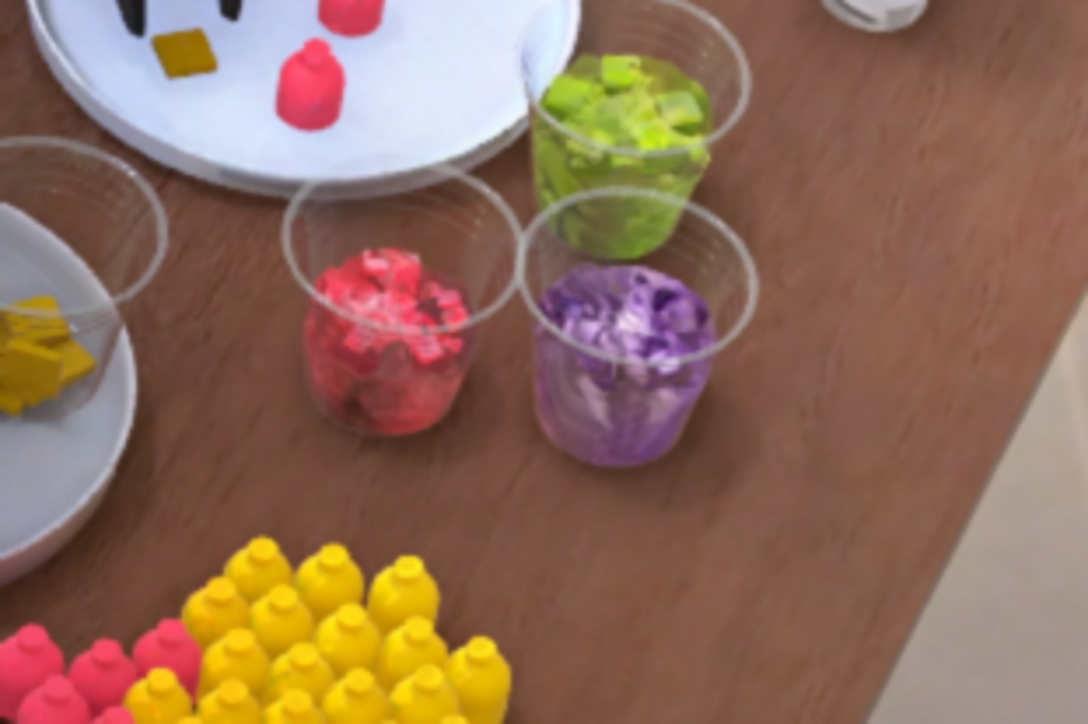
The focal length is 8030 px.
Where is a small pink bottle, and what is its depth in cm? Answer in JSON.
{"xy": [299, 99], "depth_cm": 336.7}
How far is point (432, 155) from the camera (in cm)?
338.5
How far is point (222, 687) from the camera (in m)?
3.121
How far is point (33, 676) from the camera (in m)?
3.123
